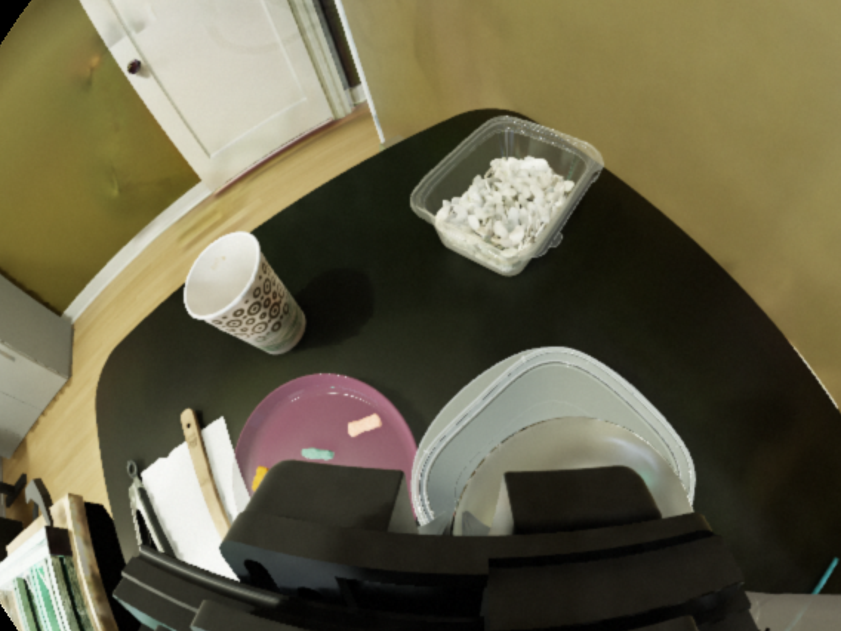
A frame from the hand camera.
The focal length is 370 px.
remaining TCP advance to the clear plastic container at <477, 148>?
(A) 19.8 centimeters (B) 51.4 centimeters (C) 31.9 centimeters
C
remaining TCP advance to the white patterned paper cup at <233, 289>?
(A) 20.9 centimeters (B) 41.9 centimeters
A
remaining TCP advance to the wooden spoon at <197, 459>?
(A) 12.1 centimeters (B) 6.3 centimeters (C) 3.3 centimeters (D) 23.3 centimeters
A
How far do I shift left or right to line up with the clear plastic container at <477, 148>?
1.8 centimeters to the right
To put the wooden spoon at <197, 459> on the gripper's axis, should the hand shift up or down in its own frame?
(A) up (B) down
B
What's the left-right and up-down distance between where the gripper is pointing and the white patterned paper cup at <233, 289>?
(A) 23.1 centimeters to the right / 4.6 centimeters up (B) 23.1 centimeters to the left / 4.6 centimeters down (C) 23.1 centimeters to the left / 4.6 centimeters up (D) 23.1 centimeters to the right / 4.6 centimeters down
C
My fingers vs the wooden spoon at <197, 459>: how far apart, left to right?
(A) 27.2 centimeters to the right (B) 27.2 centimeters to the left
B
